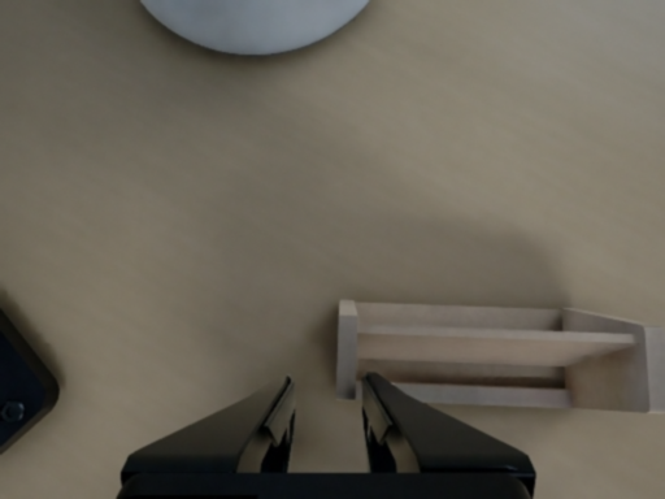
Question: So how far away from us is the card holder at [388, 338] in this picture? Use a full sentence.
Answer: The card holder at [388, 338] is at a depth of 16.2 cm.

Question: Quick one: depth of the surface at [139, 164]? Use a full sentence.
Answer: The depth of the surface at [139, 164] is 22.6 cm.

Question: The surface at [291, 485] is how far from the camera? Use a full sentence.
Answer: The surface at [291, 485] sits 7.8 cm from the camera.

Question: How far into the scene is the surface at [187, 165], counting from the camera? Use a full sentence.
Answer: Relative to the camera, the surface at [187, 165] sits at a depth of 22.6 cm.

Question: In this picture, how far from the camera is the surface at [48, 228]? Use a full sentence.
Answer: The estimated depth of the surface at [48, 228] from the camera is 22.2 cm.

